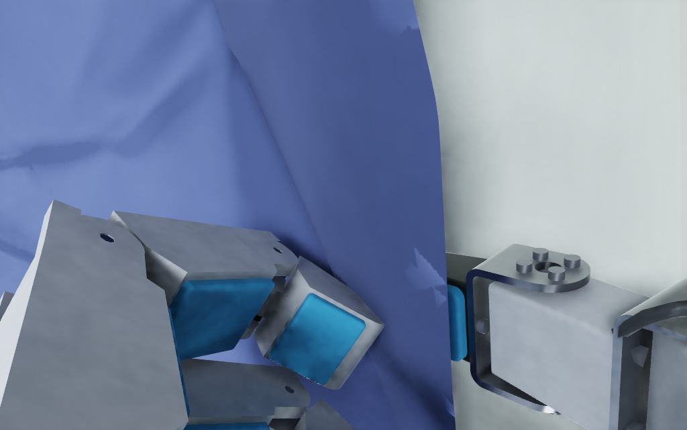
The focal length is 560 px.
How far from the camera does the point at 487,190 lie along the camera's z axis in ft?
0.587

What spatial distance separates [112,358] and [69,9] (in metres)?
0.170

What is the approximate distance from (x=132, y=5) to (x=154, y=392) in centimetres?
15.6

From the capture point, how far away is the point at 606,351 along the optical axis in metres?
0.114

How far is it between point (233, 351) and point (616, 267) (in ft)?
0.438

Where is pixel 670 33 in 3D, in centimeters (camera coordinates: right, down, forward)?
(9.0, -5.0, 15.4)

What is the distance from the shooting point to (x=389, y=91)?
11.3 cm

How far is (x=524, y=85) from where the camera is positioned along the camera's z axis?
16.7 cm

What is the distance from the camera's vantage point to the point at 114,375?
0.075 meters

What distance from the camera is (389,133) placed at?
0.390ft

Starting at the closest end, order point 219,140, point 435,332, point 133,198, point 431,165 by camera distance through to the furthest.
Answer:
point 431,165, point 435,332, point 219,140, point 133,198

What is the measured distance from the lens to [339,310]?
0.150 m

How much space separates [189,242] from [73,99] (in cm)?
11.9

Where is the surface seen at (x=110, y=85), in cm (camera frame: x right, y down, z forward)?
(-8.5, -4.7, 20.3)

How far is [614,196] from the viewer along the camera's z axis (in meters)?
0.165

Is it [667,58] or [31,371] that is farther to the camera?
[667,58]

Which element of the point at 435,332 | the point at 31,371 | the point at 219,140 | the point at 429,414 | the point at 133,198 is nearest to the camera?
the point at 31,371

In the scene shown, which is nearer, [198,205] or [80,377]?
[80,377]

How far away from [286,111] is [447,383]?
8.5cm

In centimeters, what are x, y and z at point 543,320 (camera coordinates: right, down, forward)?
(4.5, 2.4, 12.7)

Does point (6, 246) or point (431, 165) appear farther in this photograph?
point (6, 246)

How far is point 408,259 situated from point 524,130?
0.066 meters

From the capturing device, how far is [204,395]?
133 mm
